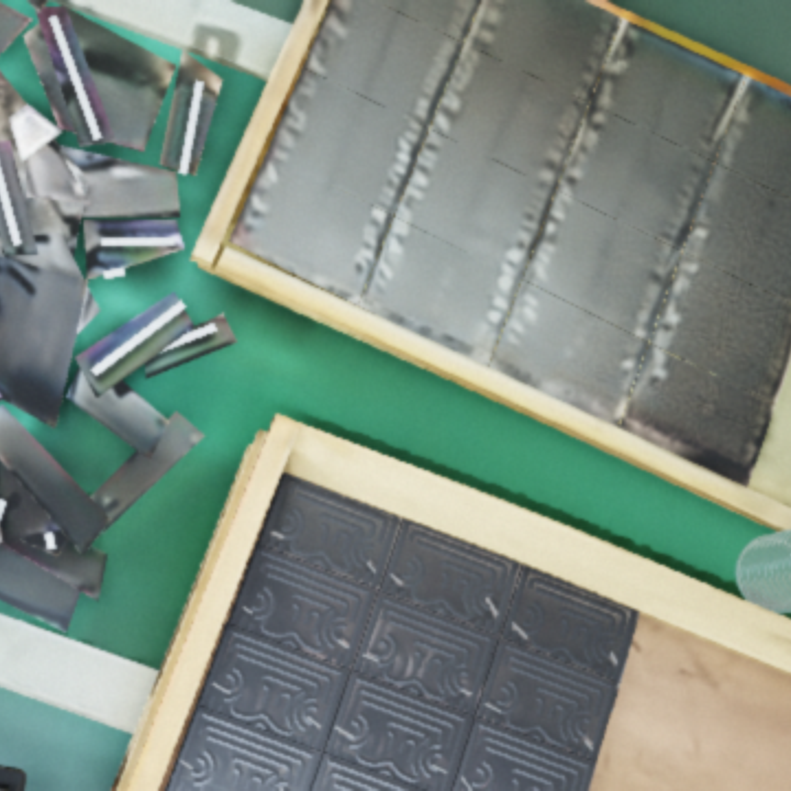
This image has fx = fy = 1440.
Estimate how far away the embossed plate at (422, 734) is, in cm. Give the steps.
Physical size ≈ 8.0 cm
Opposite edges: (336, 709), (461, 756)
Size in pixels = √((461 - 336)² + (756 - 709)²) = 134 px
Depth = focal length · physical size / size in pixels = 1440 · 8.0 / 134 = 86.0 cm
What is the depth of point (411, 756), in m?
0.856
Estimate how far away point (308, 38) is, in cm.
97.2
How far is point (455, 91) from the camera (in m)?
0.986
